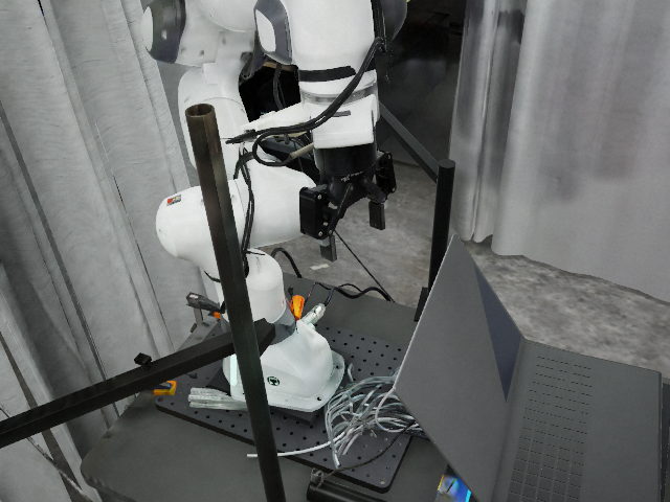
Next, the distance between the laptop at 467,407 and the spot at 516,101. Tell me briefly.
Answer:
I'd say 1.85 m.
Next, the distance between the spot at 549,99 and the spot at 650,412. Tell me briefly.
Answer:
I'd say 1.73 m.
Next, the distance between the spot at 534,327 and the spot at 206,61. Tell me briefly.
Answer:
I'd say 1.92 m.
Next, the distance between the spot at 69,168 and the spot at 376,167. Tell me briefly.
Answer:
I'd say 0.84 m.
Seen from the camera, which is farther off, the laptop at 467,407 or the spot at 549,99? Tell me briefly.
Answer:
Farther: the spot at 549,99
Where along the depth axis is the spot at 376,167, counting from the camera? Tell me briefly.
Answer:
That's 0.89 m.
